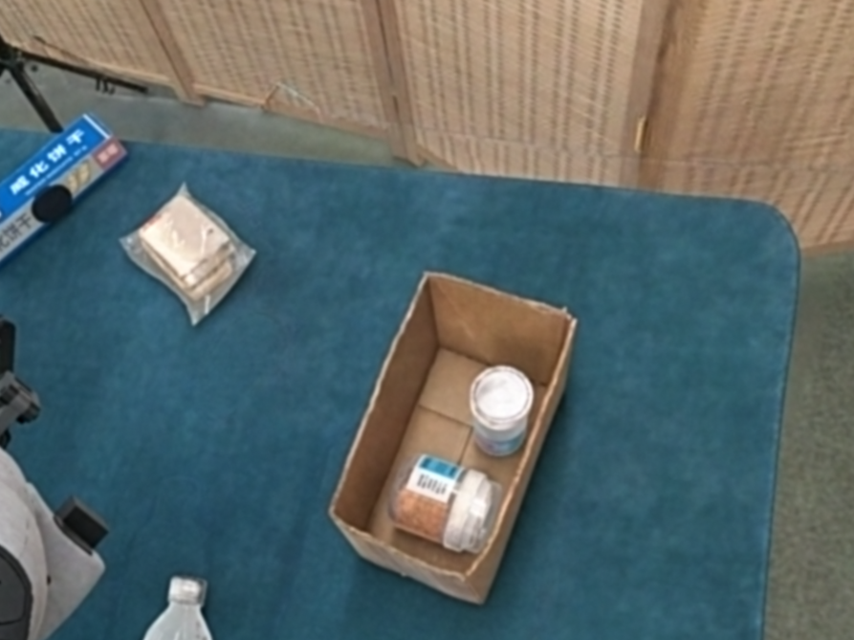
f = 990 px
how far between the bread located at (176, 254) and the jar located at (419, 481)
Answer in a sentence.
=> The bread located at (176, 254) and the jar located at (419, 481) sit about 0.357 meters from each other.
Given the black stand located at (1, 60) and the blue cookie box located at (83, 161), return the one closer to the camera. Answer in a sentence.
=> Weighing the black stand located at (1, 60) against the blue cookie box located at (83, 161) for camera distance, the nearer is the blue cookie box.
Would the jar located at (419, 481) go between two walls 0.1 meters apart?
=> Yep.
I'd like to know the distance between the blue cookie box located at (83, 161) and the black stand located at (1, 60). Answer in a sentence.
=> The distance separating the blue cookie box located at (83, 161) and the black stand located at (1, 60) is roughly 0.984 meters.
I'm trying to tell which is farther from the camera, the bread located at (176, 254) or the jar located at (419, 481). Answer in a sentence.
=> Between the bread located at (176, 254) and the jar located at (419, 481), the more distant from the lens is the bread.
